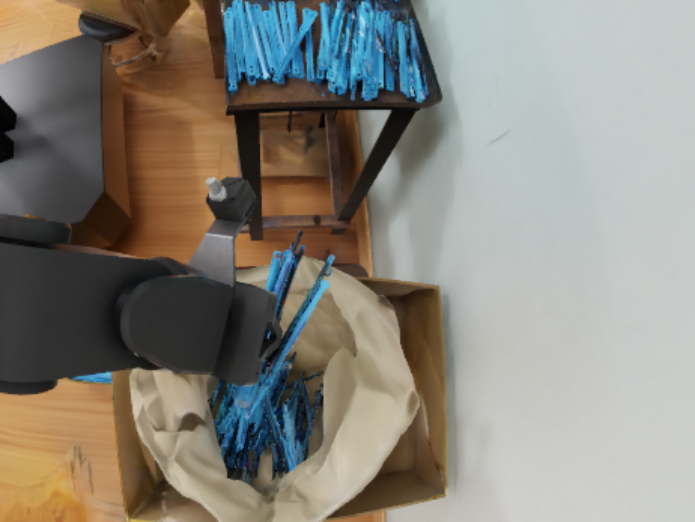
For this photo, is the spot at pixel (x=167, y=44) or the spot at pixel (x=24, y=62) closer to the camera?
Answer: the spot at pixel (x=24, y=62)
Is it the case that the spot at pixel (x=2, y=327) is closer to the camera than the spot at pixel (x=479, y=453)? True or false?
Answer: true
From the camera, how far is the blue strips @ (x=342, y=72)?
Answer: 19.7 in
